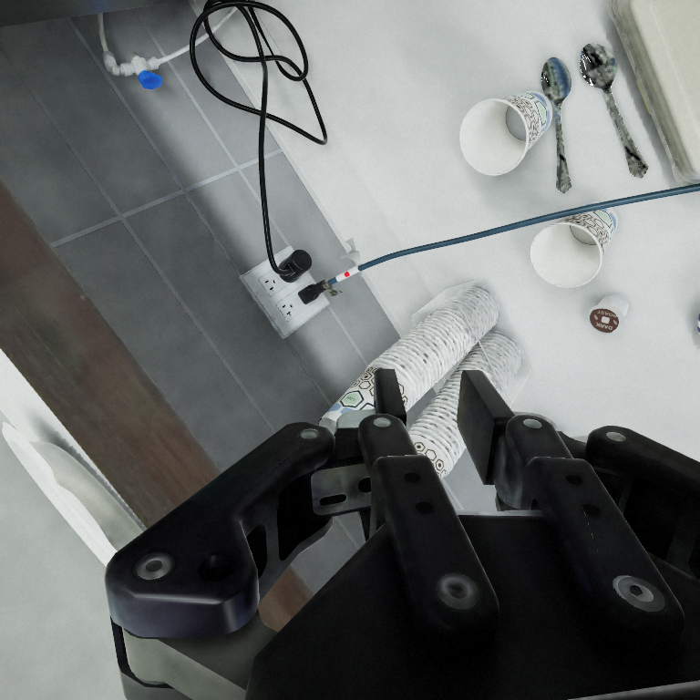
- Identify whichever of the coffee pod located at (608, 320) and the metal spoon located at (557, 71) lies farther from the camera. Answer in a sentence.
- Looking at the coffee pod located at (608, 320) and the metal spoon located at (557, 71), the one further back is the coffee pod.
- Depth ordering question: the white plate located at (87, 518) in front of the surface at (94, 118) relative to the camera?
- yes
- Between the white plate located at (87, 518) and the patterned paper cup located at (581, 235), how far is it? (Unit: m) Answer in a sentence.
- The vector from the patterned paper cup located at (581, 235) to the white plate located at (87, 518) has a length of 0.685 meters.
- Which one's nearer, the patterned paper cup located at (581, 235) or the surface at (231, 581)? Answer in a sentence.
- Looking at the patterned paper cup located at (581, 235) and the surface at (231, 581), what sits nearer the lens is the surface at (231, 581).
- Range to the surface at (431, 326)? (Unit: m) Answer in a sentence.
- Seen from the camera, the surface at (431, 326) lies at a depth of 0.778 meters.
- depth from camera for the surface at (375, 643)
(Unit: m) Answer in a sentence.
- The range from the camera to the surface at (375, 643) is 0.068 meters.
